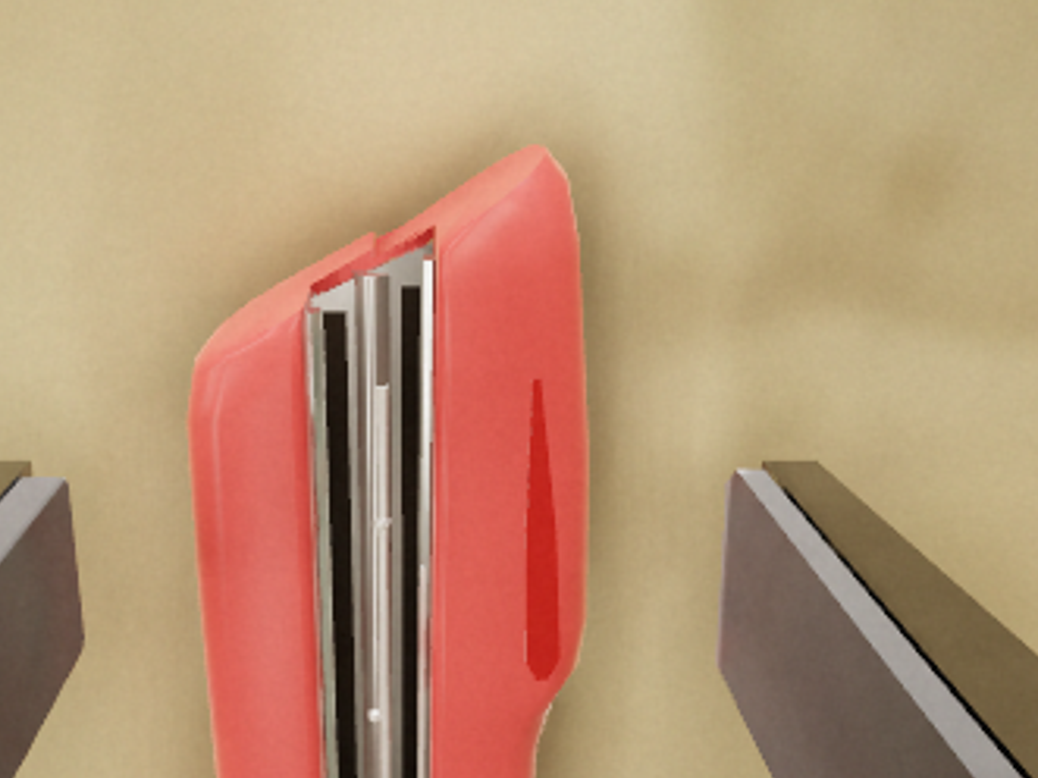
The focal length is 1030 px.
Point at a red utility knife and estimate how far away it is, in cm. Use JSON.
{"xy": [453, 538], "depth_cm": 7.9}
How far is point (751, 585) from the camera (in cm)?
7.0
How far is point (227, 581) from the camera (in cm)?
8.0
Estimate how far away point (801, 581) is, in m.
0.061
